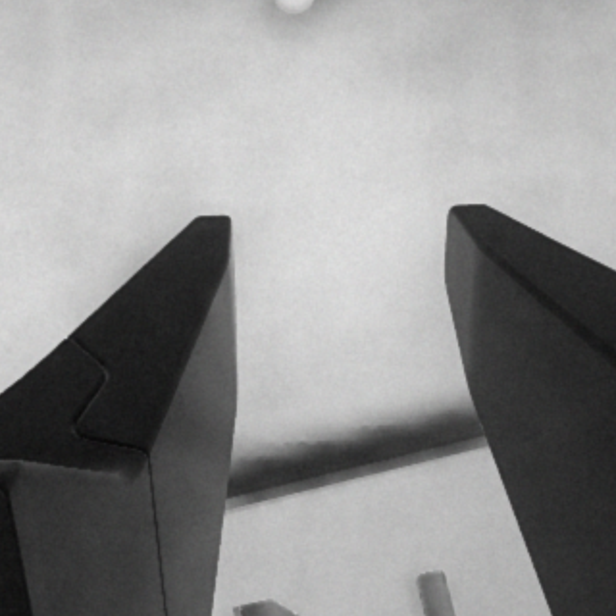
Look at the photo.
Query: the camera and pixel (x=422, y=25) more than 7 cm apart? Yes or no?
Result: yes
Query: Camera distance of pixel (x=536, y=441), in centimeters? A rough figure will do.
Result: 9 cm, roughly.
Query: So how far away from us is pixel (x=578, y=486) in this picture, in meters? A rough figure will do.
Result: Somewhere near 0.08 m.
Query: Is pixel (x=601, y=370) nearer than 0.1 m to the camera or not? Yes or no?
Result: yes
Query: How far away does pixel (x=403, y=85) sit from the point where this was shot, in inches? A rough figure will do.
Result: Somewhere near 7 in.
